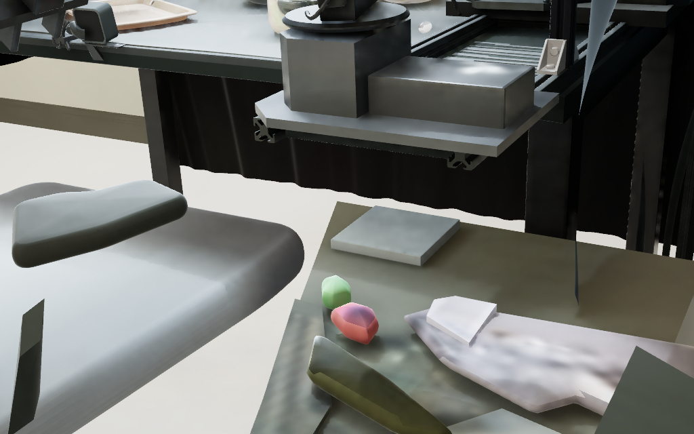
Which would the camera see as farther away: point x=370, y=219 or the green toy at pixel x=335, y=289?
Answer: point x=370, y=219
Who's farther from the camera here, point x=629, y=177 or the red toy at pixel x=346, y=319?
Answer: point x=629, y=177
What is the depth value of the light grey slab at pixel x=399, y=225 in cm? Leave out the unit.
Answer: 102.9
